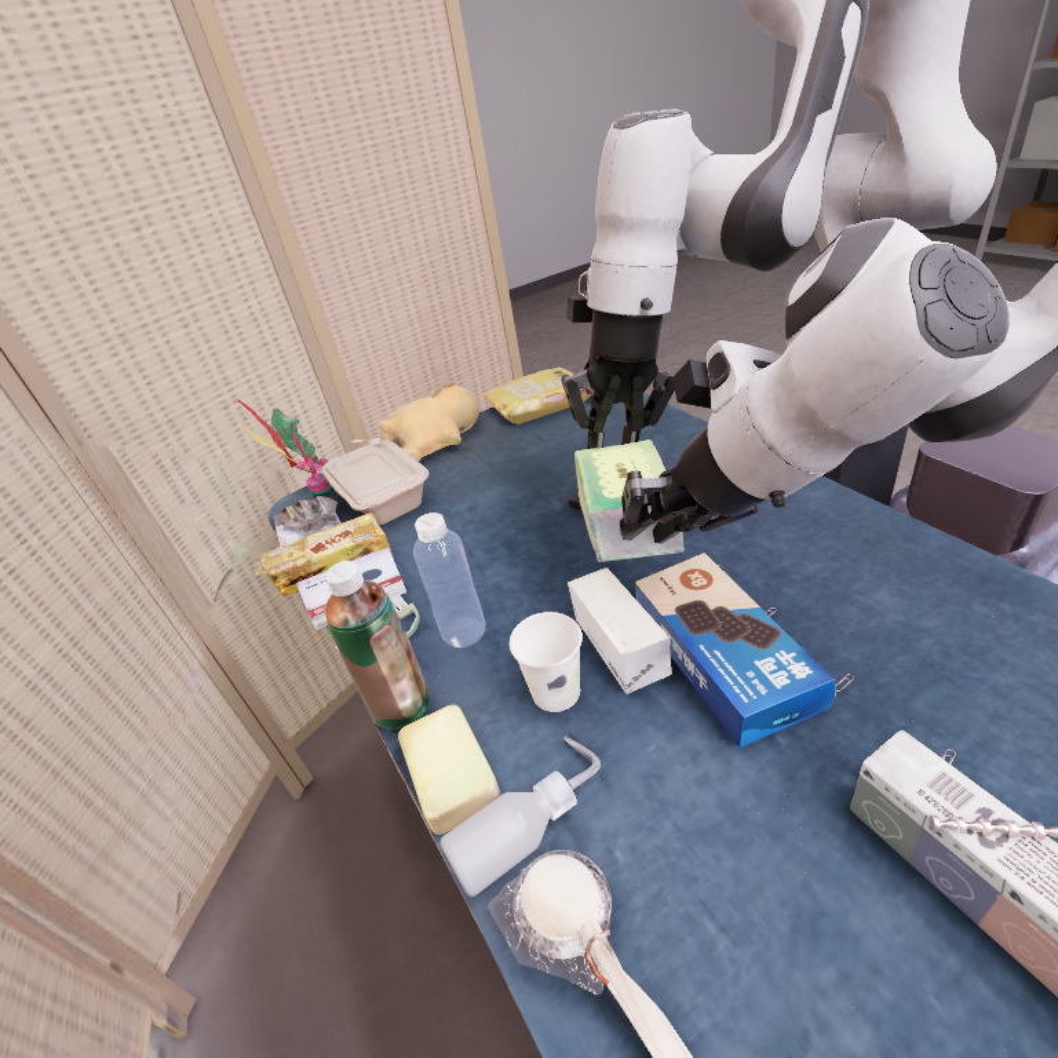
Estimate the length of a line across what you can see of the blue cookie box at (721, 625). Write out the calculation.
Physical size ~ 21.2 cm
Opposite edges: (676, 564), (793, 723)
Size in pixels = sqrt((793 - 676)**2 + (723 - 564)**2) = 197 px
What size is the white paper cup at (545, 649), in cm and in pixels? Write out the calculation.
Physical size ~ 10.2 cm
Opposite edges: (545, 613), (545, 710)
Size in pixels = 710 - 613 = 97 px
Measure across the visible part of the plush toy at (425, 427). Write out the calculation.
Physical size ~ 9.5 cm
Opposite edges: (412, 402), (437, 449)
Size in pixels = sqrt((437 - 412)**2 + (449 - 402)**2) = 53 px
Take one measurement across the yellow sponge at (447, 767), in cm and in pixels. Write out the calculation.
Physical size ~ 6.9 cm
Opposite edges: (414, 785), (481, 751)
Size in pixels = sqrt((481 - 414)**2 + (785 - 751)**2) = 75 px
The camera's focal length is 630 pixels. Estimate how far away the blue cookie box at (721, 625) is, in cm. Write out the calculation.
Depth = focal length * physical size / size in pixels = 630 * 21.2 / 197 = 67.8 cm
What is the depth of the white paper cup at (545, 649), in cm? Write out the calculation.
Depth = focal length * physical size / size in pixels = 630 * 10.2 / 97 = 66.2 cm
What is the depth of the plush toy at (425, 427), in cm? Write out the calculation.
Depth = focal length * physical size / size in pixels = 630 * 9.5 / 53 = 112.9 cm
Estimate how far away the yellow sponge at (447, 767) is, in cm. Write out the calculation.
Depth = focal length * physical size / size in pixels = 630 * 6.9 / 75 = 58.0 cm
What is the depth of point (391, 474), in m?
1.004
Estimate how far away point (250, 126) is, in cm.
106.1
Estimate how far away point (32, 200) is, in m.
0.876
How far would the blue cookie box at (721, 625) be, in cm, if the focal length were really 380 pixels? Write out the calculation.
Depth = focal length * physical size / size in pixels = 380 * 21.2 / 197 = 40.9 cm
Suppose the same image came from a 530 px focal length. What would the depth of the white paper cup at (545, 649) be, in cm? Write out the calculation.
Depth = focal length * physical size / size in pixels = 530 * 10.2 / 97 = 55.7 cm
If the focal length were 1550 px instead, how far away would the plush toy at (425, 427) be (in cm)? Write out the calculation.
Depth = focal length * physical size / size in pixels = 1550 * 9.5 / 53 = 277.8 cm
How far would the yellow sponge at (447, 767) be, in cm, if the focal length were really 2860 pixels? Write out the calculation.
Depth = focal length * physical size / size in pixels = 2860 * 6.9 / 75 = 263.1 cm
